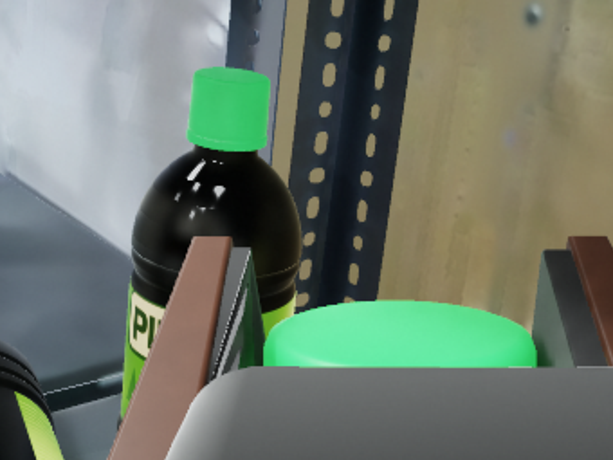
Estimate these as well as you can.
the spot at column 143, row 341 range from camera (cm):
38.1
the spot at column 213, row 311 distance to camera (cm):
9.9
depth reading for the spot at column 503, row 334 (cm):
10.3
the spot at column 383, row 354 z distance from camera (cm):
9.6
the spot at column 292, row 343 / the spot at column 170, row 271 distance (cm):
26.9
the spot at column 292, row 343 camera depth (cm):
10.0
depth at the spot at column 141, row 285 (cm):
37.9
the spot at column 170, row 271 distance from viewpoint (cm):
36.5
